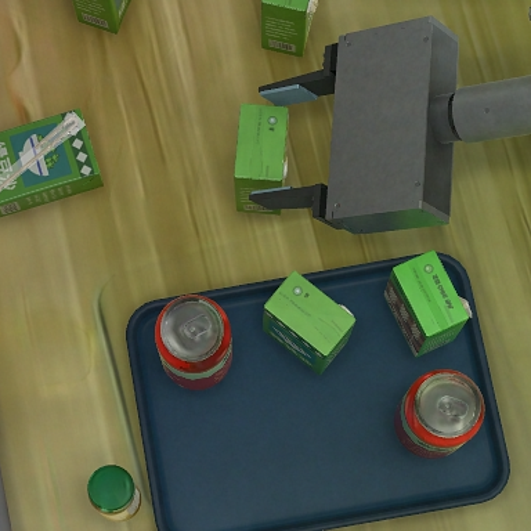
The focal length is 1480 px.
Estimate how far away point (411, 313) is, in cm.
117.3
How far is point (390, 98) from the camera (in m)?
1.115
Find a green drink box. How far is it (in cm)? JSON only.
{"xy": [286, 321], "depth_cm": 116.5}
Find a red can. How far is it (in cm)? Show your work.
Position in the image: (444, 416)
Edge pixels: (410, 386), (465, 441)
Size in pixels = √((465 - 410)² + (441 - 386)²) = 78 px
Actual size ≈ 5.9 cm
Distance = focal length × actual size / size in pixels = 1480 × 5.9 / 78 = 111.9 cm
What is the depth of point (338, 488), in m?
1.233
